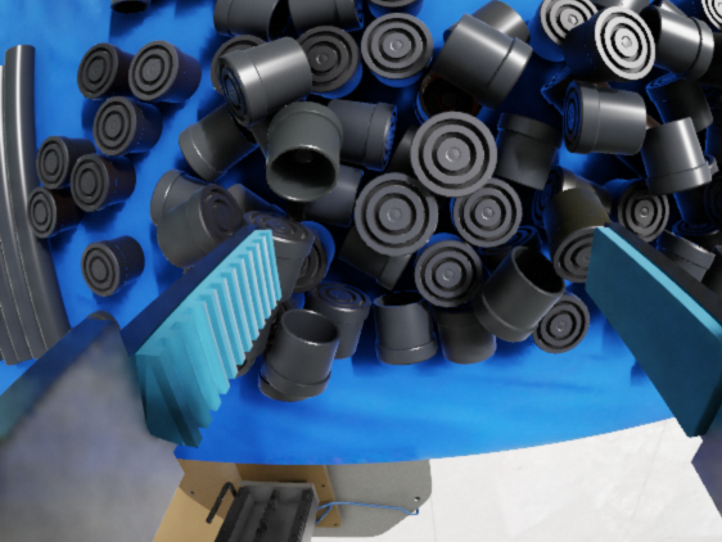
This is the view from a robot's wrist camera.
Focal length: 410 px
the tube at (35, 263) distance along gripper axis: 10.0 cm
shift to point the jaws at the cap at (116, 270): Left: 17.1 cm and down: 4.4 cm
in-plane offset from the tool axis to the point at (265, 113): Left: 6.4 cm and up: 3.0 cm
range to the cap at (116, 270): 19.2 cm
sideways offset of the tube at (35, 263) from fingertips: Left: 26.1 cm
lateral correction for the point at (159, 71): Left: 13.2 cm
the point at (265, 113) distance along gripper axis: 8.1 cm
